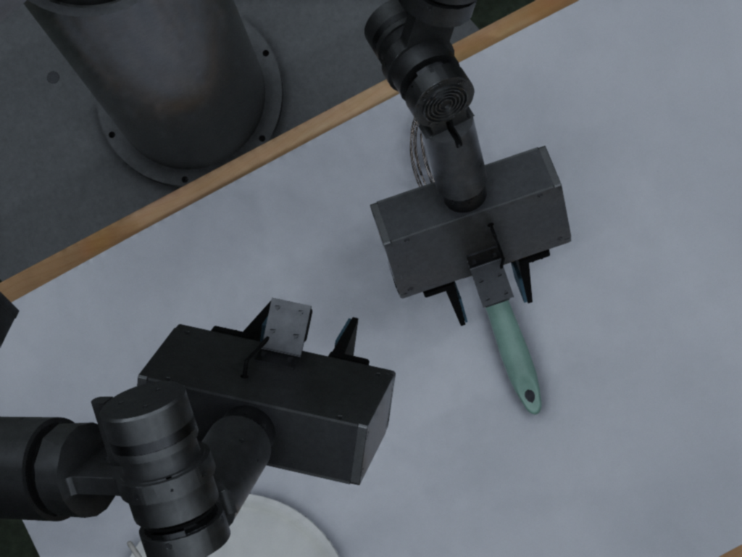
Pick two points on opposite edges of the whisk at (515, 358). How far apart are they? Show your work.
Physical span ≈ 2.5 cm
Edge pixels: (503, 363), (530, 354)
Span in pixels = √((530 - 503)² + (363 - 354)²) = 28 px
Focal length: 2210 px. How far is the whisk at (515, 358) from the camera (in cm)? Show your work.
Distance from the camera = focal length × physical span / span in pixels = 2210 × 2.5 / 28 = 197.3 cm
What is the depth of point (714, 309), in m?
1.983
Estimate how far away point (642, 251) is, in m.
1.993
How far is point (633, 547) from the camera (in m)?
1.956
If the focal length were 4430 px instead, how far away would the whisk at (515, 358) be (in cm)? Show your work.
Distance from the camera = focal length × physical span / span in pixels = 4430 × 2.5 / 28 = 395.5 cm
